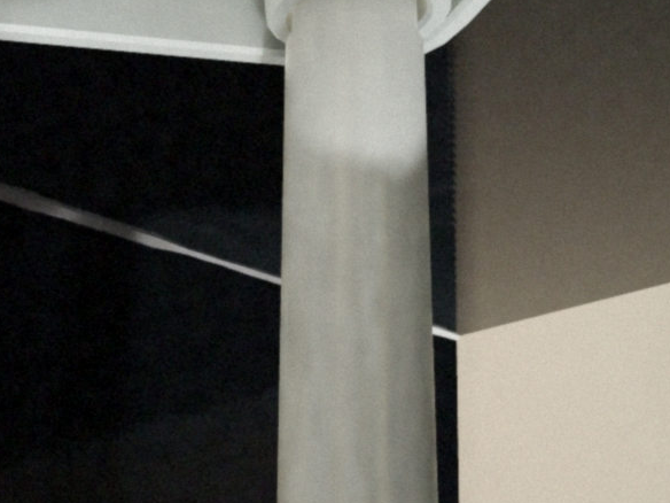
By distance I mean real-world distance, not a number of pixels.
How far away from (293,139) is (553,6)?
90 mm

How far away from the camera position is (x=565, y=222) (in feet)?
0.933

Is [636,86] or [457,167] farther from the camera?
[457,167]

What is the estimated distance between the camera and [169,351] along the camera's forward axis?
0.972 feet

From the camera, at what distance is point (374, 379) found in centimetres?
11.1

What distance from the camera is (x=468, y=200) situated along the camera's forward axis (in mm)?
274

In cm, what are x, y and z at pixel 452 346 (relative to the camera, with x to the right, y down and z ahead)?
(3.4, 2.8, 36.9)

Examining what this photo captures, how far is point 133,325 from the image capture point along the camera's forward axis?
0.955 feet

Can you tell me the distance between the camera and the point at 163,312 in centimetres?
29.8

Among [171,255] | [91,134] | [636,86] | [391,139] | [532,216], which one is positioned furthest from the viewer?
[171,255]

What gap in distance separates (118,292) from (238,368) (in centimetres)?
3.8

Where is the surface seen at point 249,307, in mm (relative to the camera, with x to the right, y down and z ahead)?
(-21, 14, 317)

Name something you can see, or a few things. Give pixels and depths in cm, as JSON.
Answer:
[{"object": "white post", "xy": [368, 55], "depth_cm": 12.2}]

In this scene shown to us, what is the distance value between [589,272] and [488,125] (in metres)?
0.090

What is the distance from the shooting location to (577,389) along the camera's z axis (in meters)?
0.422

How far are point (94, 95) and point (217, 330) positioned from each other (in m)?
0.092

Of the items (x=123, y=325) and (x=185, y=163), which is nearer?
(x=185, y=163)

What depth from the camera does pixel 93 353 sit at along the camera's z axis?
28.2 cm
